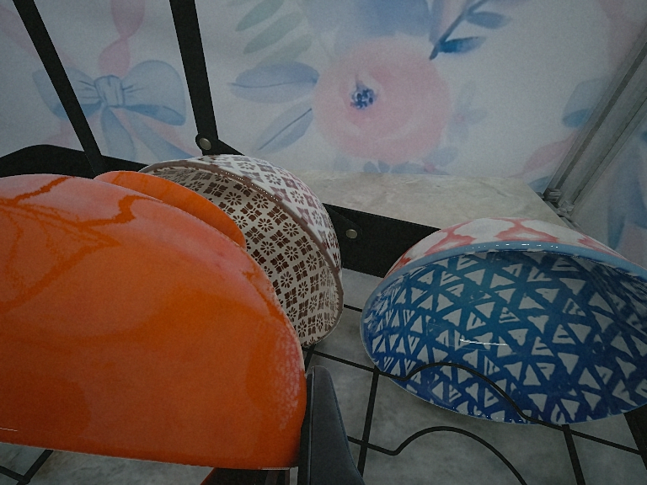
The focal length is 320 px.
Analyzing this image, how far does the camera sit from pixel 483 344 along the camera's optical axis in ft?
0.594

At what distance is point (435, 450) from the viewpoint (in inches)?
6.37

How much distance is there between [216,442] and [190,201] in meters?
0.060

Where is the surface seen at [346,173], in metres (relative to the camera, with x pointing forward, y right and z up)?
(0.370, 0.027, 0.082)

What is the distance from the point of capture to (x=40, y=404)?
3.2 cm

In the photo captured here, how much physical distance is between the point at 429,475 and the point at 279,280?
0.130 meters

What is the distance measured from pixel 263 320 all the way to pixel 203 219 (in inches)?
1.50

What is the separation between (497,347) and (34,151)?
1.125 feet

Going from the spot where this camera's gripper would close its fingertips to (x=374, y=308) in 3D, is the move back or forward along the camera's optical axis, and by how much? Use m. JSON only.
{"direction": "forward", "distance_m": 0.053}

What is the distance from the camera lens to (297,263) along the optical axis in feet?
0.656

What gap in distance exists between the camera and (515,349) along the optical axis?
173 mm

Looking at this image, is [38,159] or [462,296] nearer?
[462,296]

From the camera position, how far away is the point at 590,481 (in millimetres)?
156

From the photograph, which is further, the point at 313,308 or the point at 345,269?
the point at 345,269

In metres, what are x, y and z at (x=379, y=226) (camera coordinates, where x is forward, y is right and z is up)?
(0.195, 0.035, 0.010)

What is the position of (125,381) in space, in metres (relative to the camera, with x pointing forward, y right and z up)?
(0.037, -0.024, -0.016)

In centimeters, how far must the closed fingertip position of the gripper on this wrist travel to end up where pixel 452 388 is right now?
12.1

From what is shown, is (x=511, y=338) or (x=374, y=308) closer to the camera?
(x=374, y=308)

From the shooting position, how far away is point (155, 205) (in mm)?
65

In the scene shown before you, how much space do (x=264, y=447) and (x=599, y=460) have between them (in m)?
0.206

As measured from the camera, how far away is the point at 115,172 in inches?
3.30

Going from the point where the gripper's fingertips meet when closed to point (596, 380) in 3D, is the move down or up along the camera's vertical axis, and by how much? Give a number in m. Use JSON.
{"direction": "down", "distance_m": 0.021}

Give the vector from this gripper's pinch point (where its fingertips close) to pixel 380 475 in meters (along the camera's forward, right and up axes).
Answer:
(0.064, 0.034, -0.072)

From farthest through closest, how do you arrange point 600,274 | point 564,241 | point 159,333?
point 600,274 > point 564,241 > point 159,333

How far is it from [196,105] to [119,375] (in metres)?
0.164

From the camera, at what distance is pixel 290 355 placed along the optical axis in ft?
0.217

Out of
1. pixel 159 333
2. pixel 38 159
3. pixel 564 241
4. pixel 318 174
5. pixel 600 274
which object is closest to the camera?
pixel 159 333
